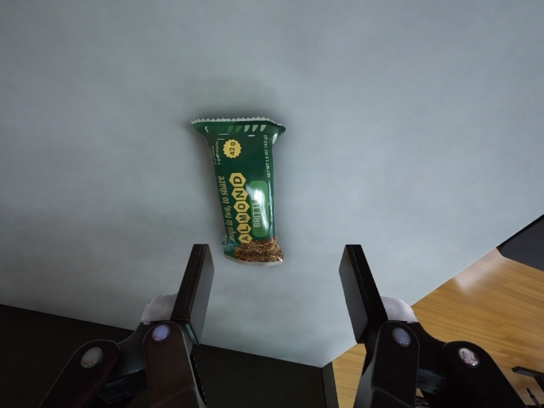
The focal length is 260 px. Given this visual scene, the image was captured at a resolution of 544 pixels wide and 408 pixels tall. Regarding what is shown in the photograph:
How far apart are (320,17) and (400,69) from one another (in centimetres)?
5.4

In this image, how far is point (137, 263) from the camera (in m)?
0.26

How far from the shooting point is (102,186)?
203 millimetres

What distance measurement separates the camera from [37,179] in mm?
199

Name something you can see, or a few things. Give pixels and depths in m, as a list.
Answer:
- green candy bar [249,189]: 0.172 m

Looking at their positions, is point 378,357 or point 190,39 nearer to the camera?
point 378,357

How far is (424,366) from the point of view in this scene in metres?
0.08

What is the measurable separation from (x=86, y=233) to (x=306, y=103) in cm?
22.1

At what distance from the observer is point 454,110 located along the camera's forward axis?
0.536ft

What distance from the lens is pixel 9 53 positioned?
147 mm

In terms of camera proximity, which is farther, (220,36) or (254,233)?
(254,233)

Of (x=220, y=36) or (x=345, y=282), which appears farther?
(x=220, y=36)

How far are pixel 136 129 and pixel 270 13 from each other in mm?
109

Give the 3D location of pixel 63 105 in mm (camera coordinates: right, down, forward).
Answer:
(-131, -62, 165)

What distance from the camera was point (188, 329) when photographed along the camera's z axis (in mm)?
94

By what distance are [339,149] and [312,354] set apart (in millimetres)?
334

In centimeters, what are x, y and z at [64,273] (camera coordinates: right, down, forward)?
(-21.8, 7.3, 27.3)

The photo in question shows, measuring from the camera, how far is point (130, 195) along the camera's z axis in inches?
8.18
